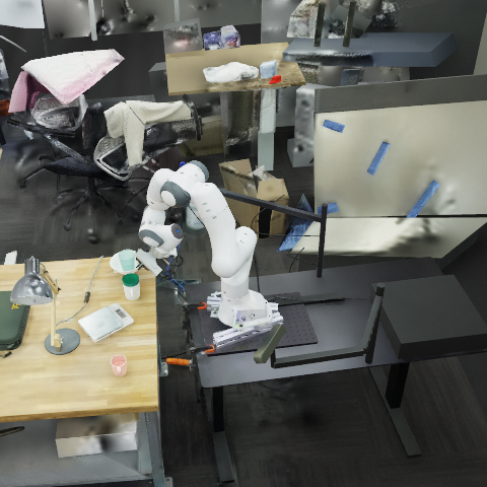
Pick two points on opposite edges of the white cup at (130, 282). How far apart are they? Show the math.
Physical size ≈ 12.0 cm
Edges: (129, 273), (132, 300)
Apparent size = sqrt((132 - 129)^2 + (300 - 273)^2) = 27 px
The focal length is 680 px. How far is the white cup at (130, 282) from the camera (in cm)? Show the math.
Distance = focal length * physical size / apparent size = 680 * 12.0 / 27 = 302.2 cm
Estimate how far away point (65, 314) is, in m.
2.965
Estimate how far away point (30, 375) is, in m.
2.694
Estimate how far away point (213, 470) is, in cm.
313.0
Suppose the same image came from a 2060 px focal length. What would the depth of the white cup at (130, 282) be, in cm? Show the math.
Distance = focal length * physical size / apparent size = 2060 * 12.0 / 27 = 915.6 cm
